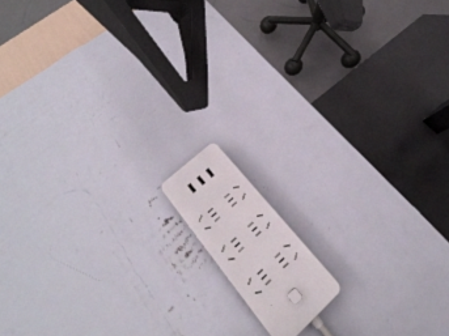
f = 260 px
Input: Along the viewing direction, how far away is the white power strip (mm)?
Output: 278 mm
Input: The length of the white power strip is what (mm)?
Output: 227 mm
Input: Estimate the white power strip's real width, not how big it looks in the image. (Unit: mm)
Output: 86 mm
